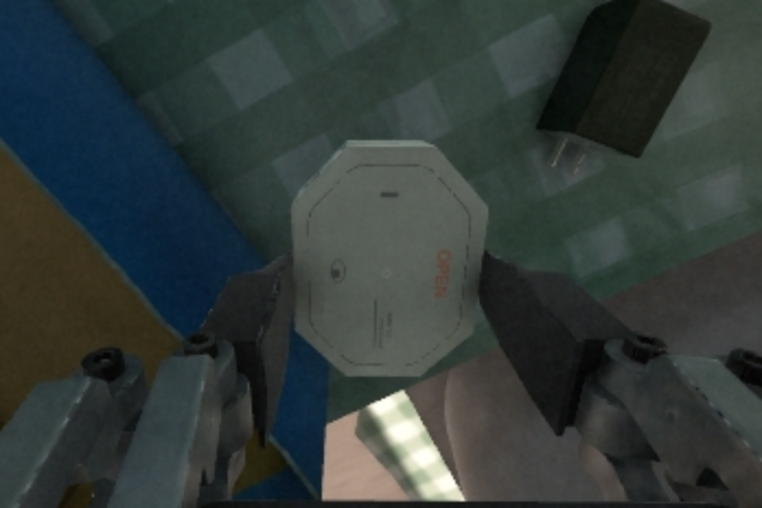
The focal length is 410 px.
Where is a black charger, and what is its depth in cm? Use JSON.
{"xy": [631, 29], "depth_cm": 17.7}
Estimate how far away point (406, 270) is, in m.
0.113
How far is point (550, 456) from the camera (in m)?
0.329
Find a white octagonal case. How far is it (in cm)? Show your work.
Position in the image: (395, 314)
Endpoints: (293, 258), (481, 258)
Apparent size = 481 - 293 = 188 px
Actual size ~ 5.2 cm
Depth = focal length * actual size / apparent size = 410 * 5.2 / 188 = 11.3 cm
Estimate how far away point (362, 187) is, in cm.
10.6
